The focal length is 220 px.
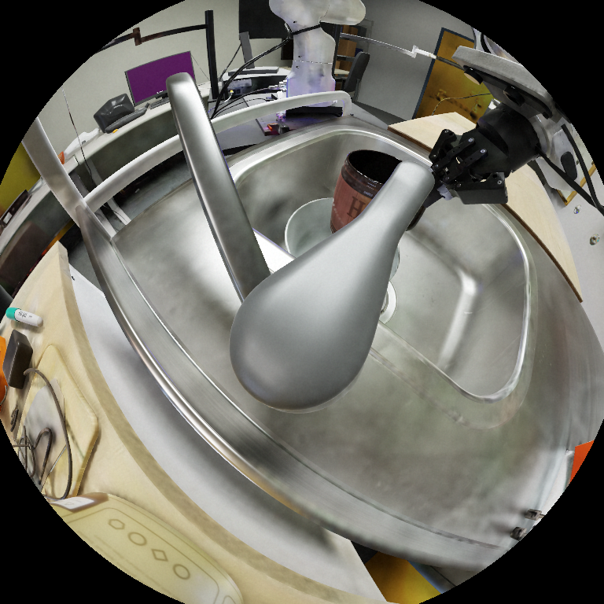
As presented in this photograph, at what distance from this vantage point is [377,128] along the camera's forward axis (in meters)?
0.354

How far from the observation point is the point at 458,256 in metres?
0.386

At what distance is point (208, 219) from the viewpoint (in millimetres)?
115

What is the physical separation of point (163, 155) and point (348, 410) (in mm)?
313

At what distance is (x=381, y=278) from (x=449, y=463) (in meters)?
0.181

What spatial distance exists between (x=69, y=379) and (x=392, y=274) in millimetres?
394

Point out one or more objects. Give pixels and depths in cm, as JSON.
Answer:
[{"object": "faucet", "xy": [217, 204], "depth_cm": 11.3}, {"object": "tap lever", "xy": [282, 354], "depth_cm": 5.2}]

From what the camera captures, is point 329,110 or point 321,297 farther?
point 329,110

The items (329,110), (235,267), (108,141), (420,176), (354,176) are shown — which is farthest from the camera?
(108,141)

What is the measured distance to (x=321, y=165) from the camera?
0.360 meters

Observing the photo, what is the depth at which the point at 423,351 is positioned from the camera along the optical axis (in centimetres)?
31.3

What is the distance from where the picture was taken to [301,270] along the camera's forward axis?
2.39 inches

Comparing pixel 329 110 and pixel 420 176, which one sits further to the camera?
pixel 329 110

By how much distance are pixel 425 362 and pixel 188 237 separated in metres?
0.240

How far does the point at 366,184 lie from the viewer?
18.2cm

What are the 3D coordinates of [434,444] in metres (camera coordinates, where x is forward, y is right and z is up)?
(0.128, 0.104, -0.112)

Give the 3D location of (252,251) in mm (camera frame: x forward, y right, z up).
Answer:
(122, -28, 29)

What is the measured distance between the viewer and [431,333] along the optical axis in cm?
32.7
